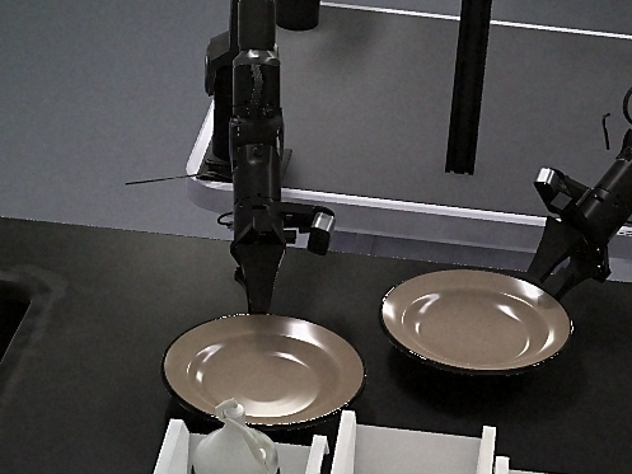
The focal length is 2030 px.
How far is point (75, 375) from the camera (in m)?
2.310
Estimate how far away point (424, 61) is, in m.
3.124
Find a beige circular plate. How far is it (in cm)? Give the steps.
Position in the image: (284, 357)
Opposite edges: (165, 350), (362, 394)
Apparent size = sqrt((362 - 165)^2 + (394 - 350)^2) = 202 px
Actual size ≈ 23.0 cm
Distance = focal length * actual size / apparent size = 2030 * 23.0 / 202 = 231.1 cm
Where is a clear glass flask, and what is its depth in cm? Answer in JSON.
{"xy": [246, 470], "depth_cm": 193.1}
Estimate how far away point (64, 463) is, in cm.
216.7
